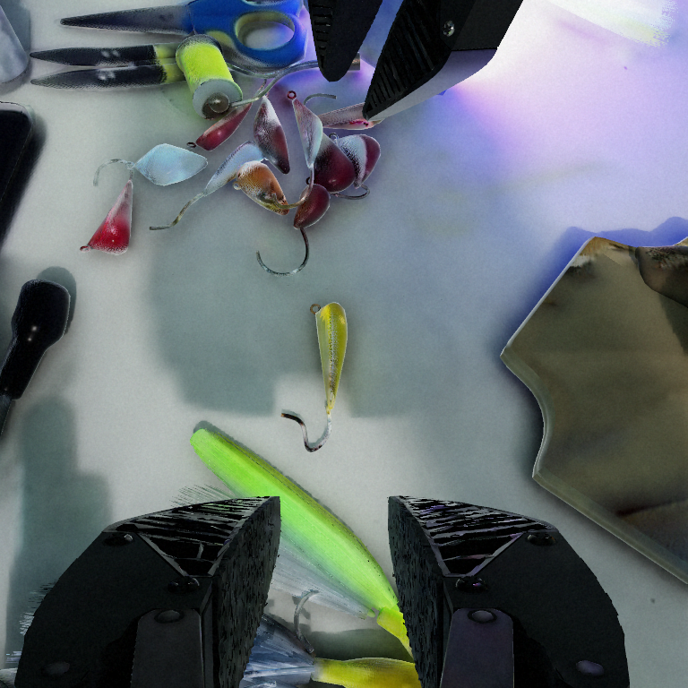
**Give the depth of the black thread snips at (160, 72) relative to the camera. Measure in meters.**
0.331 m

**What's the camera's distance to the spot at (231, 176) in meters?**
0.292 m

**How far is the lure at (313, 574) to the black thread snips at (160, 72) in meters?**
0.254 m

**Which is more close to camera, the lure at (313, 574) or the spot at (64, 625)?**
The spot at (64, 625)

